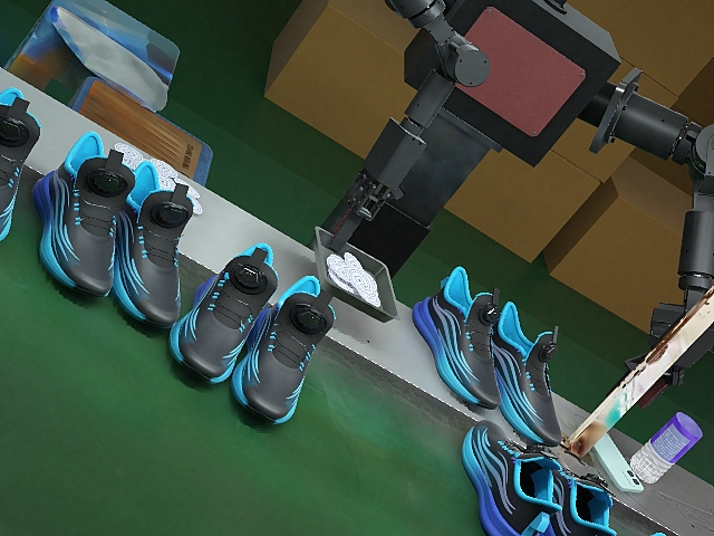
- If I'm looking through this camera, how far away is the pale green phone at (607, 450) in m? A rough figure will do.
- 2.4m
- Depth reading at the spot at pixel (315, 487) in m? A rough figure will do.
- 1.8m
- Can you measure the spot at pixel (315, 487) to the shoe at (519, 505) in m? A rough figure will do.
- 0.3m
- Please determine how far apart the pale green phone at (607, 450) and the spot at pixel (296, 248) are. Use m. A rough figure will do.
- 0.7m
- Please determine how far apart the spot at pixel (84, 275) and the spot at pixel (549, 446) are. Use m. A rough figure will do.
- 0.9m
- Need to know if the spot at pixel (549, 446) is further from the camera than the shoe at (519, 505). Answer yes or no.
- yes
